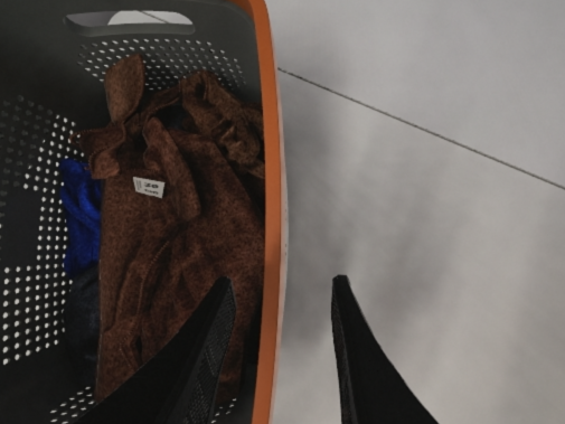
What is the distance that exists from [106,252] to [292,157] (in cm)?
23.3

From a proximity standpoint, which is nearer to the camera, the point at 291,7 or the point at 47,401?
the point at 47,401

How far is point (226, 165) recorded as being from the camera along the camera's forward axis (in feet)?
0.971

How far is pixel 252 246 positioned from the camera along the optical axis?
0.916 ft

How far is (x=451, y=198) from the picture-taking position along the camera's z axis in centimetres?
35.7

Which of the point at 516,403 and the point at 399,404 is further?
the point at 516,403

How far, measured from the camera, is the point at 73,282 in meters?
0.341

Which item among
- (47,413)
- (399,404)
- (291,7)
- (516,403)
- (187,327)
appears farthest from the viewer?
(291,7)

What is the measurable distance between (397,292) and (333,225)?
11.7 cm

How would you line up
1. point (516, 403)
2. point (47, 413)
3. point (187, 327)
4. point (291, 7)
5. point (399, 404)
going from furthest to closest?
point (291, 7) > point (516, 403) > point (47, 413) > point (187, 327) > point (399, 404)

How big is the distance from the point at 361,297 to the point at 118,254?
0.897 ft

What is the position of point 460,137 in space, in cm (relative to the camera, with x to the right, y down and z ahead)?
(23.7, -9.9, 36.4)

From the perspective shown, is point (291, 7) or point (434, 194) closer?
point (434, 194)

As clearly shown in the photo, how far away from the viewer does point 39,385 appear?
304mm

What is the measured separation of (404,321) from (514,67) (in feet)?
1.213

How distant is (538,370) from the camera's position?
1.062 feet

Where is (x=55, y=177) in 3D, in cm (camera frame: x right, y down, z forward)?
(-24.6, -3.8, 34.3)

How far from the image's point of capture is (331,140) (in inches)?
15.10

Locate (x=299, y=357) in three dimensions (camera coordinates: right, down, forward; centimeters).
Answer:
(2.3, 18.1, 36.0)

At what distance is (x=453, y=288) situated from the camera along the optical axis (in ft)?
1.134

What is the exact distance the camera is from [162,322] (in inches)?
11.15

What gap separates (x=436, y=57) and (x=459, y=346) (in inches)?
14.93

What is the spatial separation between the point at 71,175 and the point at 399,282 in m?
0.402
